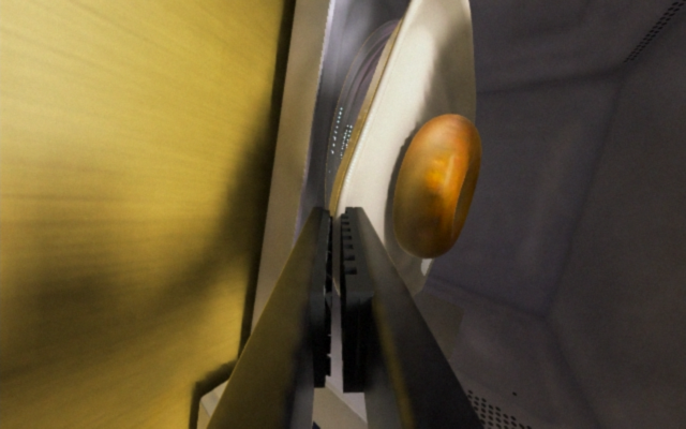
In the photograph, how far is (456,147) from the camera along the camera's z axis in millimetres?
90

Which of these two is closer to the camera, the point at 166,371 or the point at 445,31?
the point at 445,31

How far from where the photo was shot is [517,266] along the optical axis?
0.877 ft

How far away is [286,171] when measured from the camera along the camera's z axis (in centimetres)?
13.6

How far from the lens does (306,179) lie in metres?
0.129

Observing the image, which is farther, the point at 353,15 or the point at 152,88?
the point at 353,15

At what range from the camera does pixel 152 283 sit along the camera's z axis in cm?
11.9

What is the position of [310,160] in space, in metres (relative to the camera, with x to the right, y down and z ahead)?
(-0.020, -0.033, 0.128)

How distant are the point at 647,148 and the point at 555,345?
0.580 ft

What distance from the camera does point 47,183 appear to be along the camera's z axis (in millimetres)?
84

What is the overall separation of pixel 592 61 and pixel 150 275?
0.414 metres

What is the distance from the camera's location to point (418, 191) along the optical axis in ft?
0.304

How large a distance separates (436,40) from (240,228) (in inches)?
6.40

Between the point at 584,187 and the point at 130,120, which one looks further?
the point at 584,187

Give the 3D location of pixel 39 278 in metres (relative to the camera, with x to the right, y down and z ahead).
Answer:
(-0.127, 0.027, 0.087)

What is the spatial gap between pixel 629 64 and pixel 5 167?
43.1 cm

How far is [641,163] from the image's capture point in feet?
0.489
